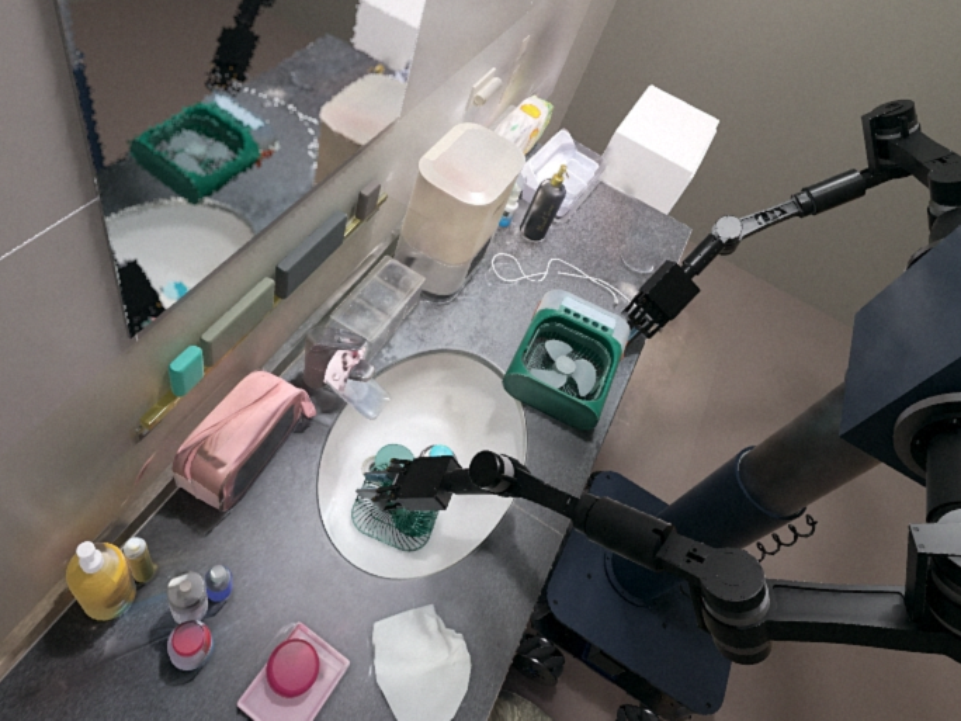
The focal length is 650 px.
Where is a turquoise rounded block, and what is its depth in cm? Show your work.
Location: (181, 378)
Opposite edges: (171, 385), (202, 354)
Apparent size = sqrt((202 - 171)^2 + (385 - 354)^2) = 44 px
Real size ≈ 5.7 cm
Depth = focal length * real size / apparent size = 650 * 5.7 / 44 = 84.2 cm
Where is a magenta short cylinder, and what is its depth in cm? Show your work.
Location: (294, 666)
Opposite edges: (274, 649), (311, 687)
Apparent size = sqrt((311 - 274)^2 + (687 - 649)^2) = 53 px
Real size ≈ 7.3 cm
Depth = focal length * real size / apparent size = 650 * 7.3 / 53 = 89.5 cm
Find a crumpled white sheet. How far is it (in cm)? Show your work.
Location: (403, 647)
Opposite edges: (378, 683), (467, 651)
Apparent size = sqrt((467 - 378)^2 + (683 - 651)^2) = 95 px
Real size ≈ 14.5 cm
Depth = focal length * real size / apparent size = 650 * 14.5 / 95 = 99.2 cm
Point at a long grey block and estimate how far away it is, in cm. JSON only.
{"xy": [233, 325], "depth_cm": 92.0}
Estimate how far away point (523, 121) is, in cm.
171.1
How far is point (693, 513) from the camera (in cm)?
140.1
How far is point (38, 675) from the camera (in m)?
0.87
